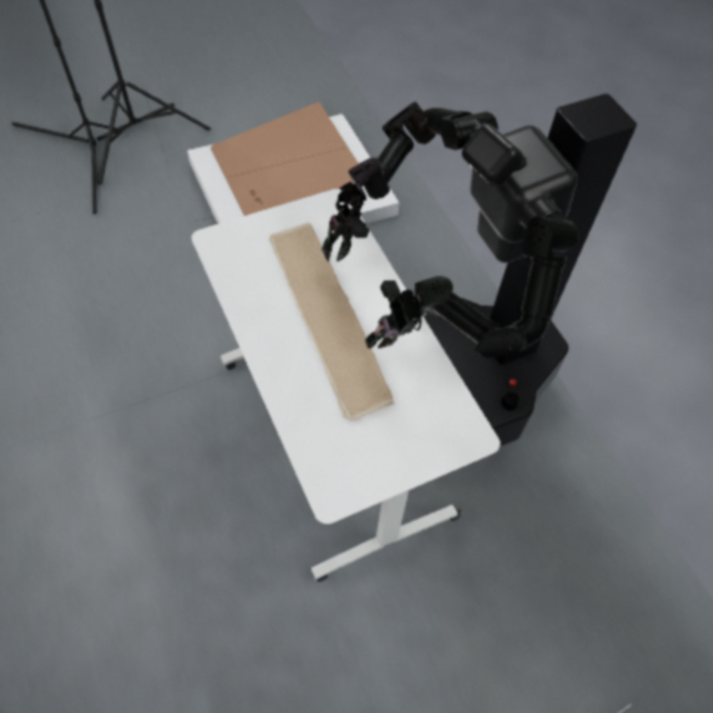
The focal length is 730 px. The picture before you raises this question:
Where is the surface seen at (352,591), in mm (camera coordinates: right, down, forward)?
(-16, 882, 2755)

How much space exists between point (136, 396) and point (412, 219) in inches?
63.96

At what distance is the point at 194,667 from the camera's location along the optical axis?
260.5cm

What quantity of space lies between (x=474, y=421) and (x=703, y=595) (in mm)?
1295

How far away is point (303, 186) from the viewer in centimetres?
371.1

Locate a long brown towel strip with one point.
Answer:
[294,245]

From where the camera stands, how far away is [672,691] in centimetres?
259.0

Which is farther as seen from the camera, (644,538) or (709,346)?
(709,346)

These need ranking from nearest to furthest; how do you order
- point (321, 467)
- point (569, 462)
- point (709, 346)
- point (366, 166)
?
point (321, 467) → point (366, 166) → point (569, 462) → point (709, 346)

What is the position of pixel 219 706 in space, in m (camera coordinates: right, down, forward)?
(-0.474, 1.209, 2.541)

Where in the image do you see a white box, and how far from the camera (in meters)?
[207, 160], 3.809 meters

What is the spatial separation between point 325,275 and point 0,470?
1591mm

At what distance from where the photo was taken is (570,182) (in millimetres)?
1989

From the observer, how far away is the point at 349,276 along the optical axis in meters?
2.55

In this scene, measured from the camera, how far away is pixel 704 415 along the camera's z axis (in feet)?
10.43

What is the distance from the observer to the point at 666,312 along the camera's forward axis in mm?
3470

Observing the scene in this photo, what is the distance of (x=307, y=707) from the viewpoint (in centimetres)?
254.4

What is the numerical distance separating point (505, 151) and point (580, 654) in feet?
6.02

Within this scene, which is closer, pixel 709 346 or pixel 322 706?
pixel 322 706
